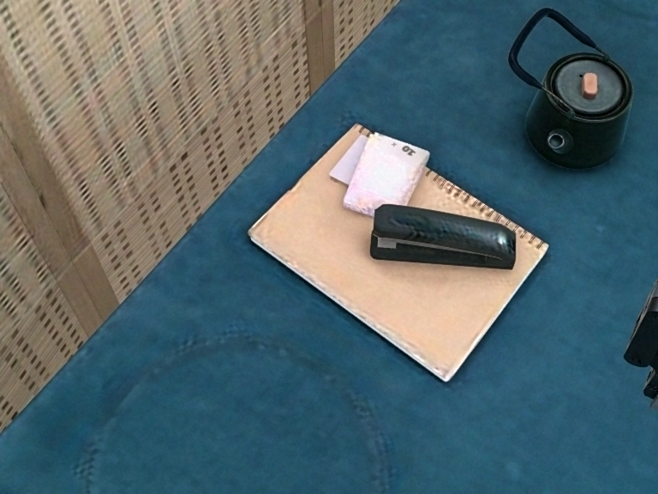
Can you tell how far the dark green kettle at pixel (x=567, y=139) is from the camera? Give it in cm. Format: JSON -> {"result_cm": 83.2}
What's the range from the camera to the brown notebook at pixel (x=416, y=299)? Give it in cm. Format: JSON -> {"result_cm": 81.6}
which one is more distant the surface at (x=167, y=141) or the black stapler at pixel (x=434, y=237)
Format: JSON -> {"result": "surface at (x=167, y=141)"}
